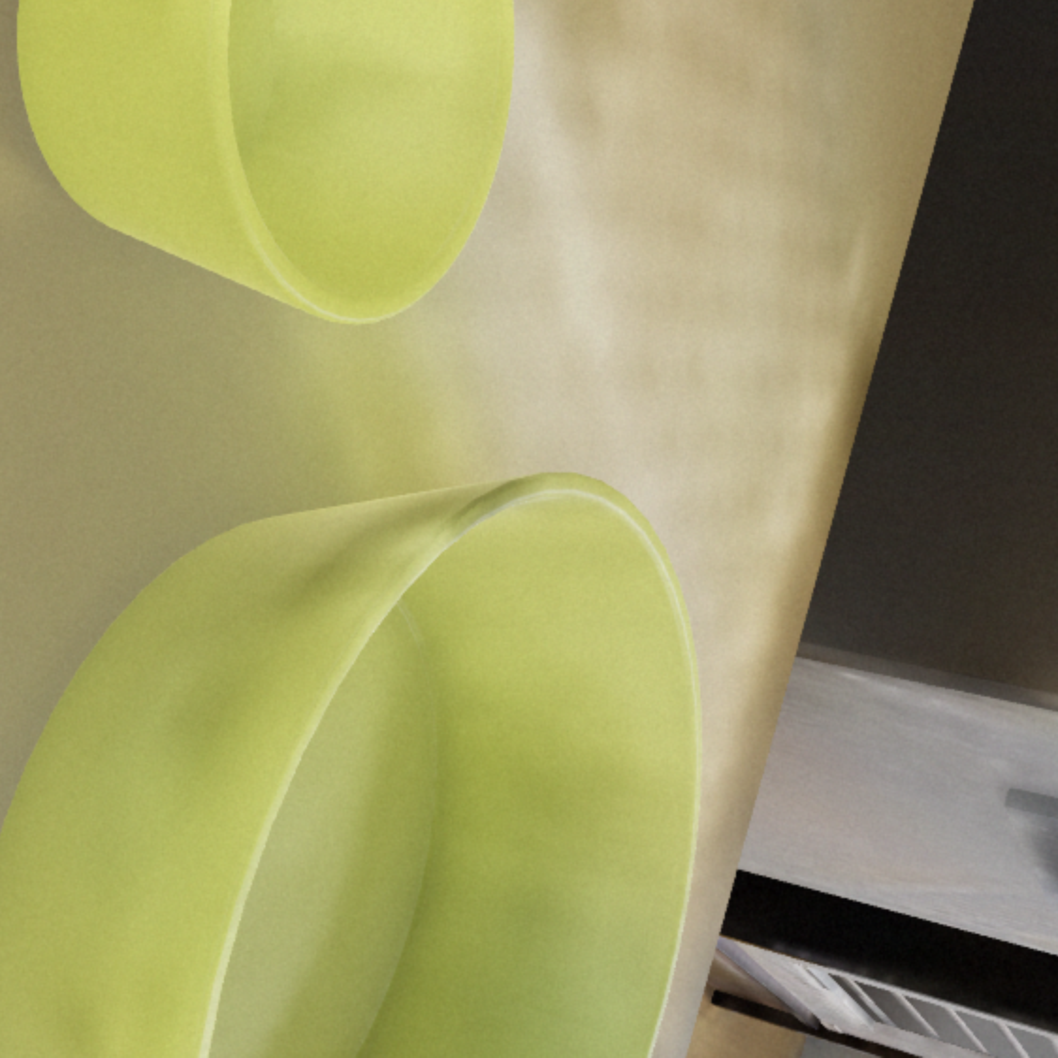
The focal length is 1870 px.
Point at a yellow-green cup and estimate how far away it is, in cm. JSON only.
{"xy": [319, 123], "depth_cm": 21.1}
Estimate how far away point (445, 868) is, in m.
0.27
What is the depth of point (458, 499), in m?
0.20
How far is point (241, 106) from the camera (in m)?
0.21
